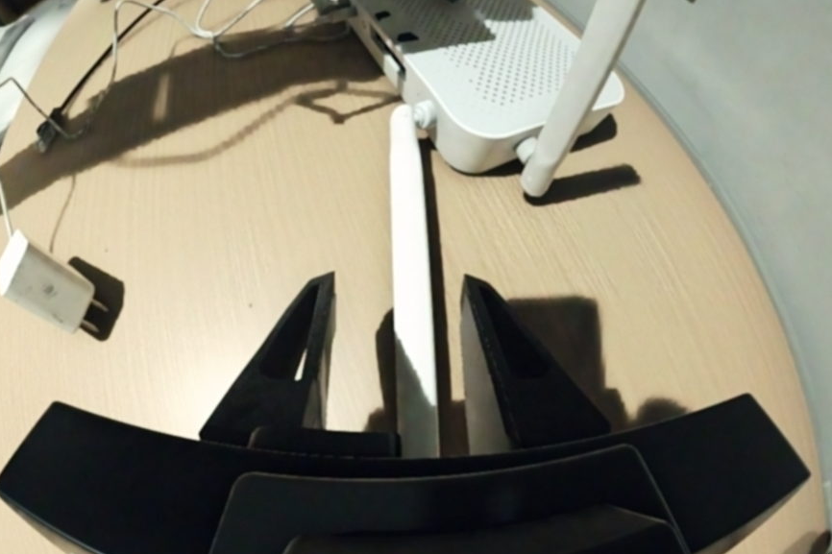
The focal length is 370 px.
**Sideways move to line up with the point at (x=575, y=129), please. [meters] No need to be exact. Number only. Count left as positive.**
-0.07

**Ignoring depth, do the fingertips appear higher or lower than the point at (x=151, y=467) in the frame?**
higher

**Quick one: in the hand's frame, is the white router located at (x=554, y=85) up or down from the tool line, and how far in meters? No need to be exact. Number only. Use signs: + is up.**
0.06

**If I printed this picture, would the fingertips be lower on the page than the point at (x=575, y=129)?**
yes

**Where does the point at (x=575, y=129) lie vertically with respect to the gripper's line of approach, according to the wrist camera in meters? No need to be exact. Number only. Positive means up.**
0.05

